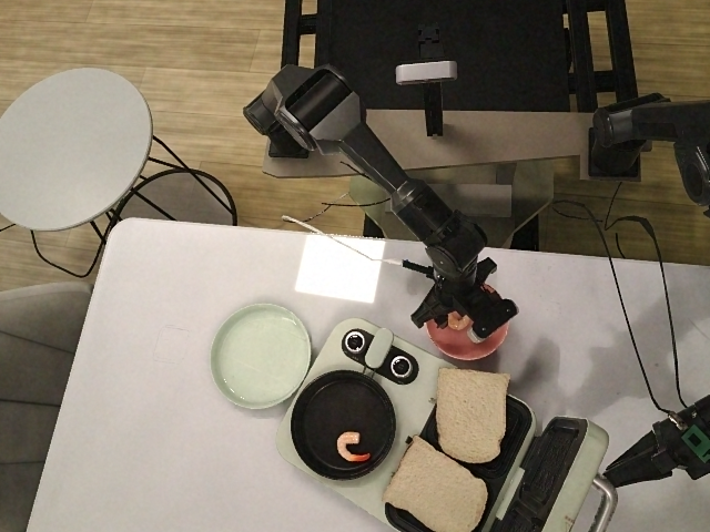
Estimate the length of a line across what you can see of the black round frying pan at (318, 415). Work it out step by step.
Actual size: about 15.4 cm
Edge pixels: (294, 406), (392, 403)
Size in pixels = sqrt((392 - 294)^2 + (406 - 403)^2) = 98 px
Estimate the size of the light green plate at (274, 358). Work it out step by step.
Actual size: about 18.2 cm
Edge pixels: (260, 303), (260, 408)
Size in pixels = 408 - 303 = 105 px
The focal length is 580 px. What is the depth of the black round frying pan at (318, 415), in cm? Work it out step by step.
Depth = focal length * actual size / size in pixels = 580 * 15.4 / 98 = 91.1 cm
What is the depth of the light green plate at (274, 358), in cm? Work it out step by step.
Depth = focal length * actual size / size in pixels = 580 * 18.2 / 105 = 100.5 cm
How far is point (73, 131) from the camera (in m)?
1.476
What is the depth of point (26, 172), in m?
1.462
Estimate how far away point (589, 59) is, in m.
1.113
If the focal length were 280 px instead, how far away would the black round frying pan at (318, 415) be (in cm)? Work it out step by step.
Depth = focal length * actual size / size in pixels = 280 * 15.4 / 98 = 44.0 cm
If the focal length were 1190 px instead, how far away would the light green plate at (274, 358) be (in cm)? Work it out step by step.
Depth = focal length * actual size / size in pixels = 1190 * 18.2 / 105 = 206.3 cm
